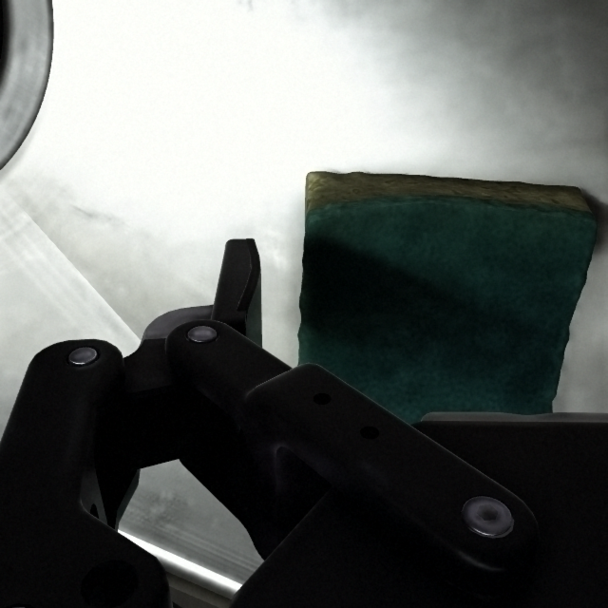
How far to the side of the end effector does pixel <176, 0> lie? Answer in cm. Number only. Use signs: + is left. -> +6.3
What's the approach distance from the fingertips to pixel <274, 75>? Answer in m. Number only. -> 0.025
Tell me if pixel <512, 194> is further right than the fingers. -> Yes.
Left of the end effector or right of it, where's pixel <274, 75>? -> left
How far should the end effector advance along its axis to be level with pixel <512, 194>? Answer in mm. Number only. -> 8
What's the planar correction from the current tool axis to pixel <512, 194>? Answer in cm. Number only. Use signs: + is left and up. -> [-2.0, +1.2]
